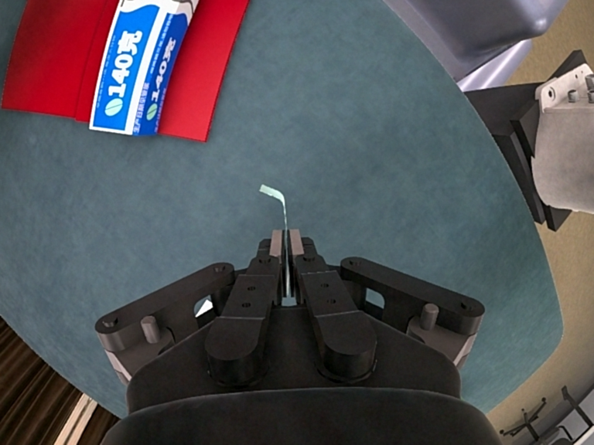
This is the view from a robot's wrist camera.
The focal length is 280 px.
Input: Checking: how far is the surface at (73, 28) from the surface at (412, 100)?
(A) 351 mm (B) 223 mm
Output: A
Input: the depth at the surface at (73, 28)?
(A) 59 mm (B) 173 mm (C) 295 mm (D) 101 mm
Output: B
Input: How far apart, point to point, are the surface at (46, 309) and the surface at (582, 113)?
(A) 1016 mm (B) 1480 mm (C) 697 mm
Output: C
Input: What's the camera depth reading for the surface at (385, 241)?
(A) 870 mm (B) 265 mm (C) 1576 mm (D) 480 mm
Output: B
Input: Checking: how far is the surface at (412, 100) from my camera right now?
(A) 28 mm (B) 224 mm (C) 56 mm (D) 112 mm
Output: B
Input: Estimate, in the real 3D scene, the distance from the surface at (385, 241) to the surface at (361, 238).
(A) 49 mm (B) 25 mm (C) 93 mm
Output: B
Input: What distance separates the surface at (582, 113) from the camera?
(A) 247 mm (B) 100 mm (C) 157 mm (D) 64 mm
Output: C
